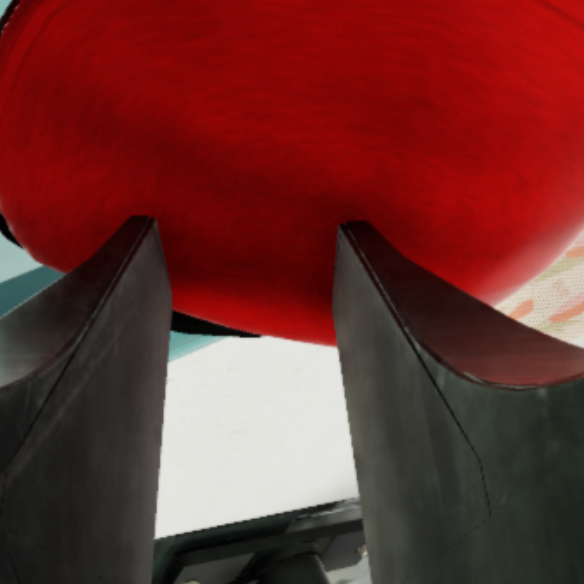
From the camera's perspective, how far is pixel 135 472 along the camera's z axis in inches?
4.28

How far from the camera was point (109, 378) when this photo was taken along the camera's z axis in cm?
9.3

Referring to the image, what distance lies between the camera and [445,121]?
0.111m

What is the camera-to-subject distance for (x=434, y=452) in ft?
0.241

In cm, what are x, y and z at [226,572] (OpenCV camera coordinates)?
(-5.1, 21.7, 57.6)

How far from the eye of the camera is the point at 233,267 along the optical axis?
13.6 centimetres

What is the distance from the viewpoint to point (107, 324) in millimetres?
93

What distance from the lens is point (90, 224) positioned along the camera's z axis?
5.11 inches

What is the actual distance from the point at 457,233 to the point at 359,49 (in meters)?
0.038

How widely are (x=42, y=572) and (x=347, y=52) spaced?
74mm

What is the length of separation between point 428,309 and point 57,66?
62 millimetres

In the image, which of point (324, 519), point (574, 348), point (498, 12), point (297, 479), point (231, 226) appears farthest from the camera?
point (324, 519)

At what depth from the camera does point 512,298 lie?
1.412 ft

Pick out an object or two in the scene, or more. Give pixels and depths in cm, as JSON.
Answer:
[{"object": "bright red bra", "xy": [507, 109], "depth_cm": 10.9}]

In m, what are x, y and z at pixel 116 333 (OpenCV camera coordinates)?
(-0.023, 0.005, 0.097)

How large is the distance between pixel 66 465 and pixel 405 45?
6.8 cm

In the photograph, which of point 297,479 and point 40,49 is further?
point 297,479

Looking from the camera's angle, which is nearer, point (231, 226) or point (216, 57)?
point (216, 57)
